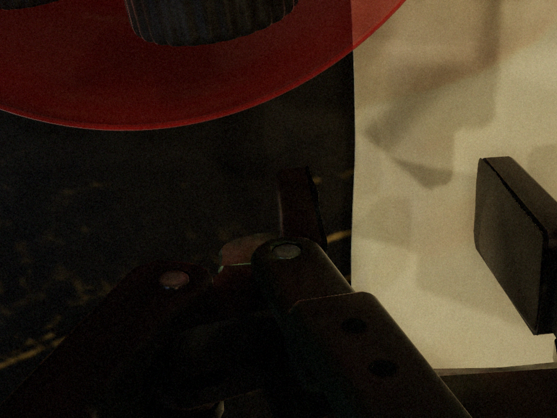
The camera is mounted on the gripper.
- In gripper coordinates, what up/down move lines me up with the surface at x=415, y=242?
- 1.8 cm down
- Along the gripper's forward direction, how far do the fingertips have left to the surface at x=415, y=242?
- 1.6 cm
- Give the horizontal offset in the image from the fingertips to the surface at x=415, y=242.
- 1.0 cm to the right
